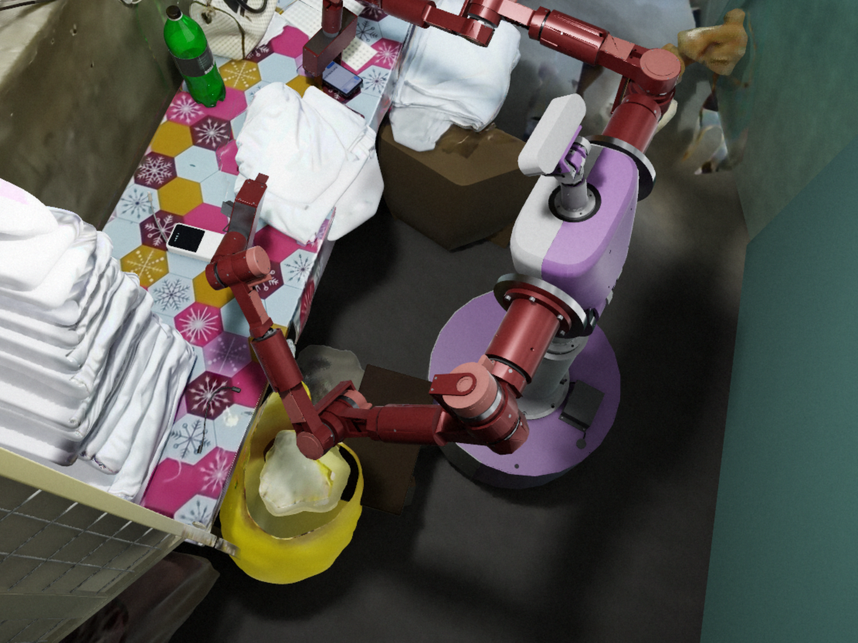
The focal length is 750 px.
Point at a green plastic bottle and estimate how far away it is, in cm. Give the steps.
Pixel: (204, 69)
Edge pixels: (177, 68), (212, 52)
Size in the image = √((212 − 177)² + (68 − 52)²) = 38 px
True size ≈ 8.8 cm
Distance = focal length × true size ÷ size in the image = 750 × 8.8 ÷ 38 = 173.7 cm
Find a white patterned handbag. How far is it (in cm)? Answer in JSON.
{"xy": [241, 18], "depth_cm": 189.2}
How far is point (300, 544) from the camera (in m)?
1.723
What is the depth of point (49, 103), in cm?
148.6
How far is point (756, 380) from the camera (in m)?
2.332
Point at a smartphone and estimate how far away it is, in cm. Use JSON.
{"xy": [342, 75], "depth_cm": 195.4}
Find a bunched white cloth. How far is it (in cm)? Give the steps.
Pixel: (274, 125)
Edge pixels: (244, 118), (338, 176)
Size in the image = √((338 − 244)² + (176 − 118)²) = 110 px
True size ≈ 26.3 cm
Distance = focal length × true size ÷ size in the image = 750 × 26.3 ÷ 110 = 179.3 cm
